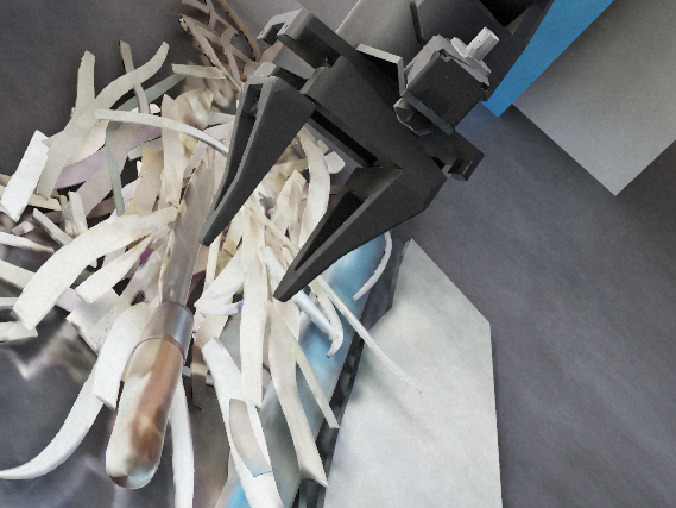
Operator: Can you measure the thin off-white strip at (329, 415) to the spot at pixel (225, 303)? In centimetres, please. Number only.
Robot: 9.0
Operator: What's the depth of the thin off-white strip at (329, 415) in this frame? In centimetres, please. Number only.
Robot: 73.5
Operator: The spot at pixel (605, 127) — depth? In centimetres, please. Number only.
Robot: 136.5
